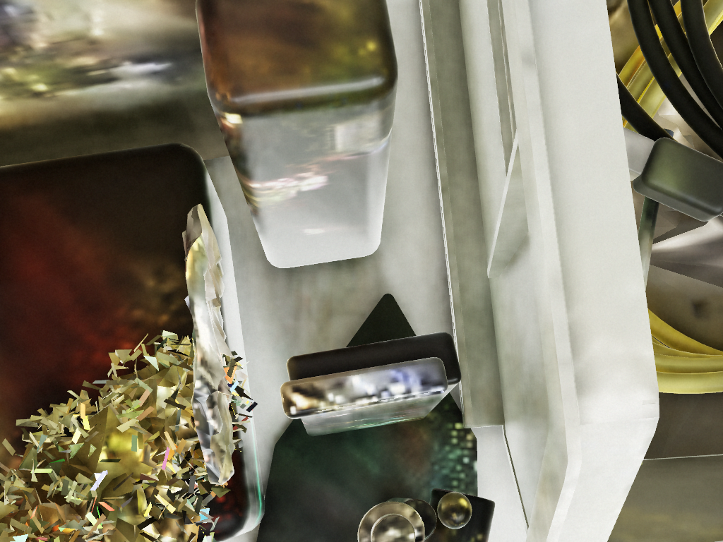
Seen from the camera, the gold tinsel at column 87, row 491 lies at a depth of 0.231 m.
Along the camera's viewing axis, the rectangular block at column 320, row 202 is 0.299 m out.
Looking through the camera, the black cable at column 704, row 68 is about 0.250 m away.
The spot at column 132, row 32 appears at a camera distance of 0.277 m.
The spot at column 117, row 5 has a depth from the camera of 0.261 m.
